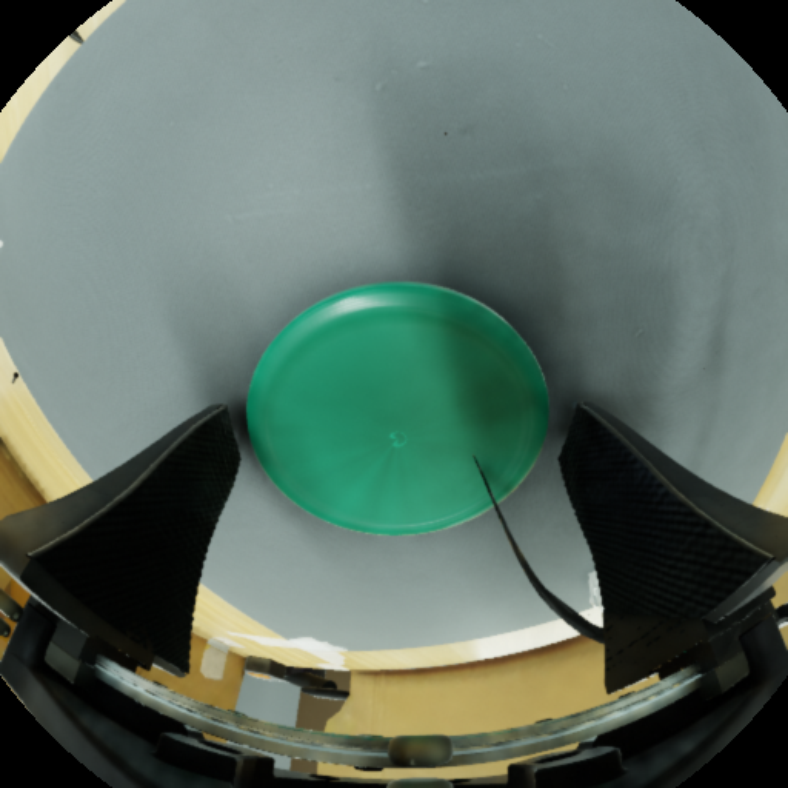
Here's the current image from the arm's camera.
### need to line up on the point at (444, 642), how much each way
I'd say 38mm right and 224mm down.

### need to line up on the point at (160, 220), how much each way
Move 65mm left and 62mm up to align with the point at (160, 220).

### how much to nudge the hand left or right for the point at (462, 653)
Best guess: 61mm right.

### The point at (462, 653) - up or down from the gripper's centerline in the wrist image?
Go down.

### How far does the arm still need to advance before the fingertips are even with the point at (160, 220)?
Around 7mm to go.

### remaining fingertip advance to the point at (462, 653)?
About 8mm, forward only.

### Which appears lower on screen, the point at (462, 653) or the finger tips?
In the photo, the point at (462, 653) appears lower than the finger tips.

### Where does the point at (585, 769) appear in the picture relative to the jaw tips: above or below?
In the picture, the point at (585, 769) is below the jaw tips.

